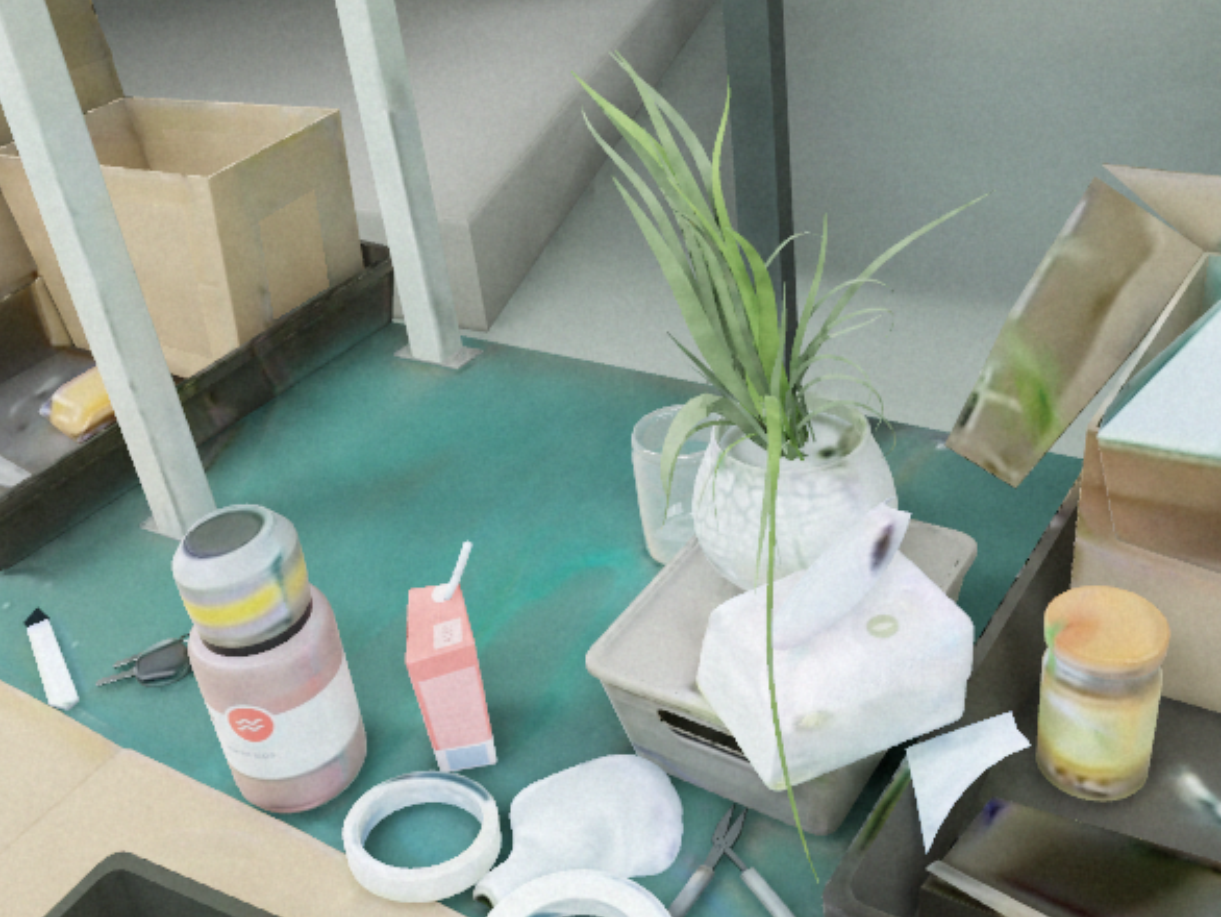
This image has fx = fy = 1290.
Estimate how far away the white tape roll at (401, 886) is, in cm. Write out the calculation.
Physical span ≈ 9.5 cm
Edges: (343, 836), (500, 836)
Apparent span = 500 − 343 = 157 px
Distance from the camera = focal length × physical span ÷ apparent span = 1290 × 9.5 ÷ 157 = 78.1 cm
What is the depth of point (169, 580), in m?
1.088
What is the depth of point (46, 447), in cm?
131.4
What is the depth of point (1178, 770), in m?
0.762
